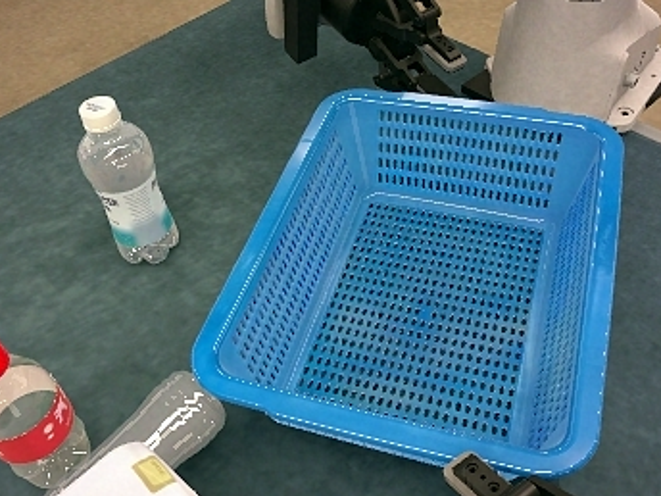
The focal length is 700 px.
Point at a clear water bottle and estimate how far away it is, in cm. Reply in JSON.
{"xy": [143, 216], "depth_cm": 61.9}
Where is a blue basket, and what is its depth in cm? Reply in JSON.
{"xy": [585, 297], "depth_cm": 48.1}
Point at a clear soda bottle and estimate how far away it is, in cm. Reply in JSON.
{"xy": [24, 425], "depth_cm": 45.6}
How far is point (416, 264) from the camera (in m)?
0.64
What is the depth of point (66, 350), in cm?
60.9
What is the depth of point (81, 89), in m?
0.87
